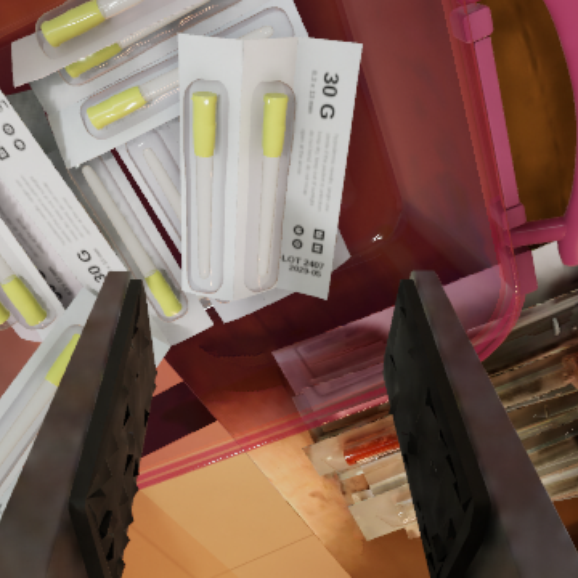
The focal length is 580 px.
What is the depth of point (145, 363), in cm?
10.2
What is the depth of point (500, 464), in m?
0.070
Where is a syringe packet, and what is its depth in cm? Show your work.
Pixel: (575, 360)
Edge pixels: (547, 354), (562, 394)
Size in the image = √((562 − 547)² + (394 − 354)²) = 43 px
True size ≈ 1.6 cm
Depth = focal length × true size ÷ size in the image = 580 × 1.6 ÷ 43 = 21.6 cm
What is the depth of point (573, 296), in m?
0.224
